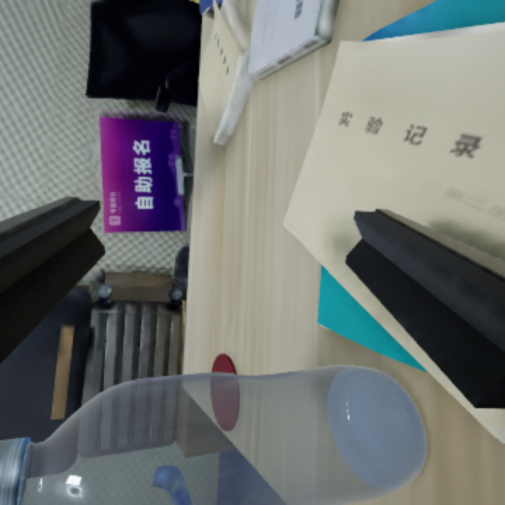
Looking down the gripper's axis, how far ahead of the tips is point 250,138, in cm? Approximately 31.5 cm.
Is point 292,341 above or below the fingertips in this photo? Below.
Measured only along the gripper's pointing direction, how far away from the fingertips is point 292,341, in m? Approximately 0.118 m.
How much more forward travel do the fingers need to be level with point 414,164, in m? Approximately 0.034 m.
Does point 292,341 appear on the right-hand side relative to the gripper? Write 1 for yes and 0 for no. 1
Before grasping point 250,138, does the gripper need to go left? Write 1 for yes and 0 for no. 0
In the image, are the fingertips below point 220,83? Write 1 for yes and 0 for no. 1.
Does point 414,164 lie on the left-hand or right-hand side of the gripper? Right.
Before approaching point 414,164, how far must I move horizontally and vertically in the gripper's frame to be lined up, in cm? Right: 9.3 cm, then up: 1.9 cm.
